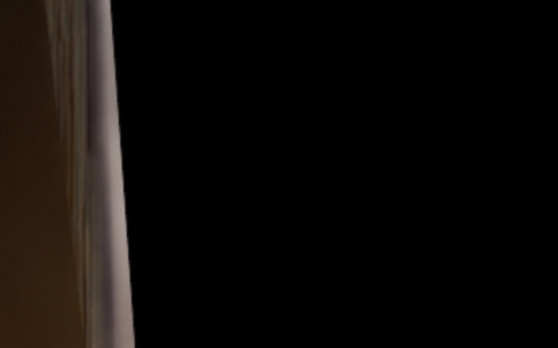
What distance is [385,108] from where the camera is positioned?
1.063 metres

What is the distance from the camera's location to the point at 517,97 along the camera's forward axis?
102.8cm

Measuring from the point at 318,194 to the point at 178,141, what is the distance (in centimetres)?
9.3

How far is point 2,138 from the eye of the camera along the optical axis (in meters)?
1.041

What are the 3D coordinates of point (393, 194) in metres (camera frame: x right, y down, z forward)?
(0.070, 0.013, 1.132)

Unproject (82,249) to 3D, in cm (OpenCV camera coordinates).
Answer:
(-12.3, 4.7, 115.7)

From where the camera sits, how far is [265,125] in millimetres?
1104

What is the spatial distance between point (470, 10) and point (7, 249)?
0.341 m

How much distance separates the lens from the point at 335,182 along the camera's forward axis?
3.725 feet

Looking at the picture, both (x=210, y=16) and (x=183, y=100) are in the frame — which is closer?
(x=210, y=16)

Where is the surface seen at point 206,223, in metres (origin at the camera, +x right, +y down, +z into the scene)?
(-0.048, 0.032, 1.208)

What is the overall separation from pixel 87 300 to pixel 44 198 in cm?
14.4

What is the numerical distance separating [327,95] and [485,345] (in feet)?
0.891

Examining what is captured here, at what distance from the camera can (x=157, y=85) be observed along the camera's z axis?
1.096 m

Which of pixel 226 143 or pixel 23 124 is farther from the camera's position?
pixel 226 143

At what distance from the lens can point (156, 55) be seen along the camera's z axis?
1.072 meters

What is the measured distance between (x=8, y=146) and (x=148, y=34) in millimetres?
102

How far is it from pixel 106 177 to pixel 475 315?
0.260 metres

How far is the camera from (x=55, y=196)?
3.536 ft

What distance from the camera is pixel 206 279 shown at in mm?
1267
